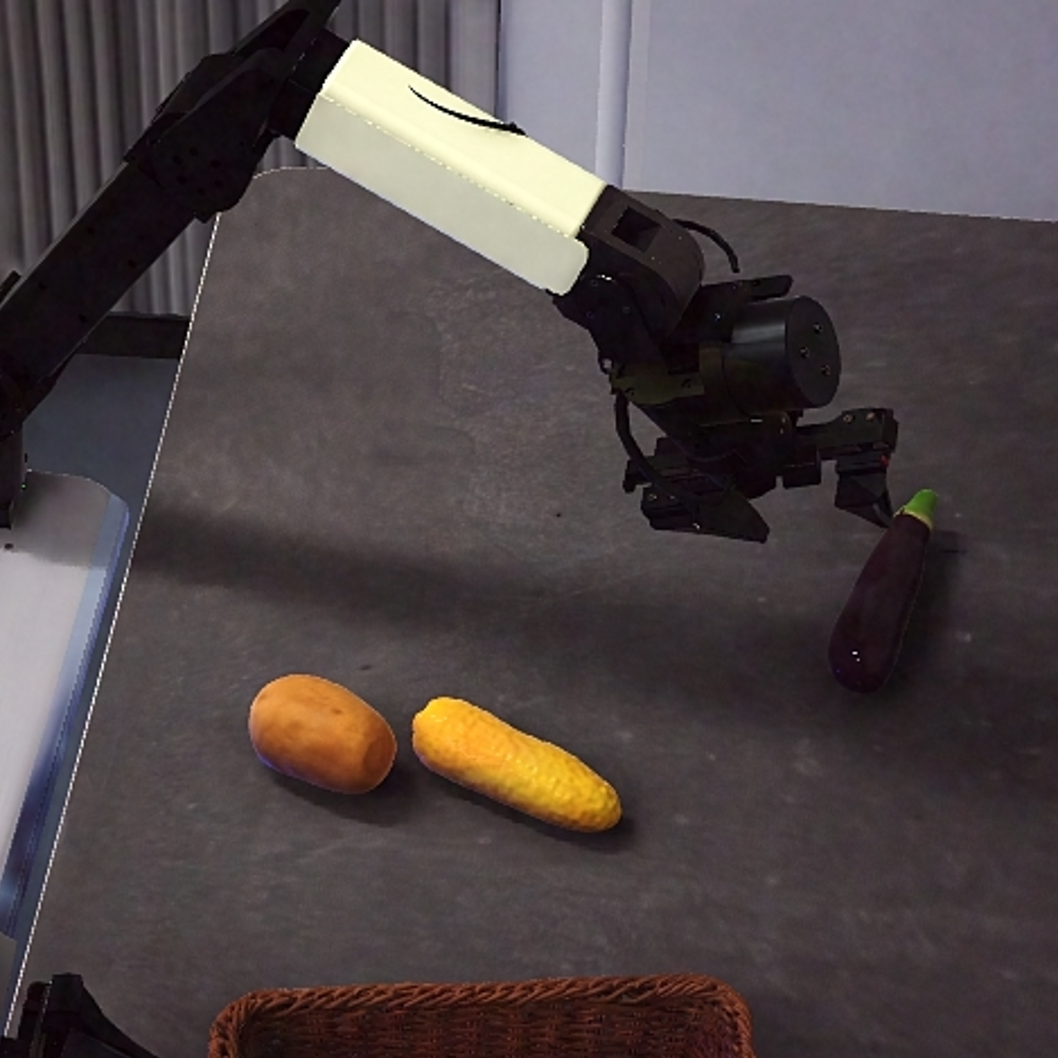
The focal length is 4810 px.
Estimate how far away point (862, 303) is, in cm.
311.8
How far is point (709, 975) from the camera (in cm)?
268.1
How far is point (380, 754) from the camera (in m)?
2.759
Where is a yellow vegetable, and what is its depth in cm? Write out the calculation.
Pixel: (589, 806)
Edges: (415, 719), (617, 821)
Size in the image = √((617 − 415)² + (821 − 719)²) = 226 px
Actual size ≈ 13.3 cm
Distance from the camera = focal length × actual size / size in the image = 4810 × 13.3 / 226 = 283.1 cm
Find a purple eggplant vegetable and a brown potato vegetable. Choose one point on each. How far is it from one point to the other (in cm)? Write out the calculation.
Purple eggplant vegetable: at (869, 637), depth ≈ 282.3 cm
Brown potato vegetable: at (287, 727), depth ≈ 276.7 cm
Gap in the image plane ≈ 34.5 cm
Depth gap = 282.3 − 276.7 = 5.6 cm
Distance = √(gap in the image plane² + depth gap²) = √(34.5² + 5.6²) = 35.0 cm
